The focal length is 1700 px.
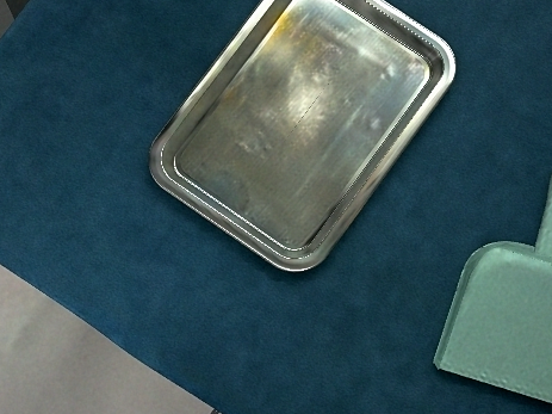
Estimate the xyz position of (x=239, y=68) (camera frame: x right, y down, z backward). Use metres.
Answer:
(-0.033, -0.124, -1.524)

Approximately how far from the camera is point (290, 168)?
1.499 m

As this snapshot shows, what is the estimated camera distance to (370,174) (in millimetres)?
1483

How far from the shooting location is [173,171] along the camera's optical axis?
1.498 m

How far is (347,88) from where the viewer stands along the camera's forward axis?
1517 mm

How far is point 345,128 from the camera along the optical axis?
59.37 inches

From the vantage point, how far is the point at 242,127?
1510 millimetres

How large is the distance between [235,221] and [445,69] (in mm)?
230

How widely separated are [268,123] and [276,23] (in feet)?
0.311

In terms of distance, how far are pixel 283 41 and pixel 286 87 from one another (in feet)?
0.145

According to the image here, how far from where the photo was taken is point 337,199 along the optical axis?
1491 millimetres

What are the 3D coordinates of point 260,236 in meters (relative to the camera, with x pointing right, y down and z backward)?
(-0.013, 0.026, -1.477)

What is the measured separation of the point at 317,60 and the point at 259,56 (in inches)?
2.07

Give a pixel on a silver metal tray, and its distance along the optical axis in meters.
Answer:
[289, 180], 1.497 meters

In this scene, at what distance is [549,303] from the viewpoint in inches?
57.04
